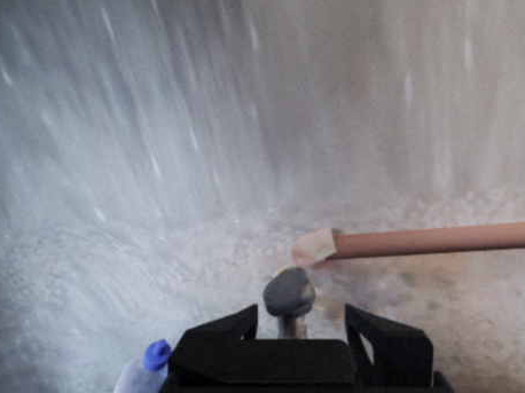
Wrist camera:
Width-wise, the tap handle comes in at 0.036 m.
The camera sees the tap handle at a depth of 0.189 m.
